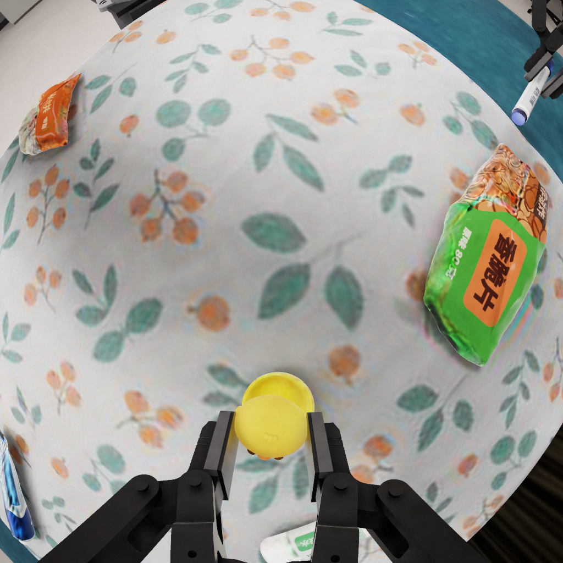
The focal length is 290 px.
Question: how far away is the yellow rounded toy seen at column 254, row 423 from the camera in this shot
[A] 11 cm [B] 7 cm
Answer: A

Question: Point column 72, row 145 and the white marker pen seen at column 524, row 107: which is further from the camera?
[A] point column 72, row 145 [B] the white marker pen seen at column 524, row 107
Answer: A

Question: How far back from the lens is point column 182, row 97?
[A] 22 cm [B] 46 cm [C] 96 cm
Answer: A

